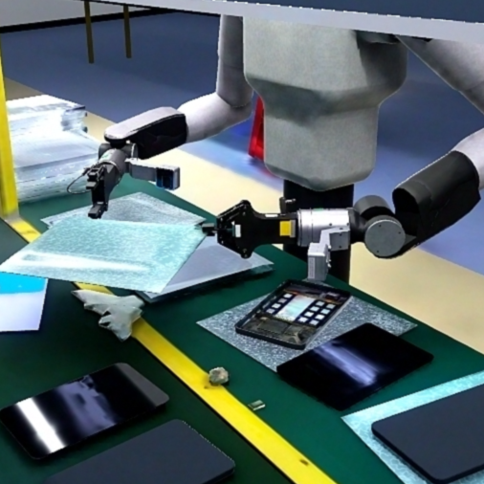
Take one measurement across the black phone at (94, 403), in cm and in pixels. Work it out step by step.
Actual size ≈ 19.9 cm
Opposite edges: (13, 436), (150, 381)
Size in the image = √((150 − 13)² + (436 − 381)²) = 148 px
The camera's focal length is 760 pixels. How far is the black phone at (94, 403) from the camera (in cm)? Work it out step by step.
Distance from the camera = focal length × actual size ÷ size in the image = 760 × 19.9 ÷ 148 = 102.2 cm
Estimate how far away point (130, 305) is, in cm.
124.2
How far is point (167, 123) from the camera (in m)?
1.61
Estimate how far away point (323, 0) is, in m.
0.59
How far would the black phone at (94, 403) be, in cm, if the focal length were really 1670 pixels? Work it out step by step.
Distance from the camera = focal length × actual size ÷ size in the image = 1670 × 19.9 ÷ 148 = 224.5 cm
